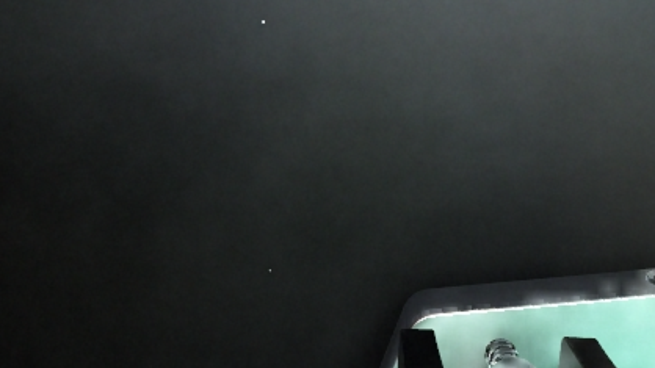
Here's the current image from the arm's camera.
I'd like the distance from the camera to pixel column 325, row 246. 8.1 inches
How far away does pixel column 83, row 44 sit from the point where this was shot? 7.8 inches
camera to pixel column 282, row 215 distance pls 8.0 inches
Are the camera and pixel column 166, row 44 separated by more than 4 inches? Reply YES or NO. YES
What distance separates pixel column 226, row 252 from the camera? 8.2 inches
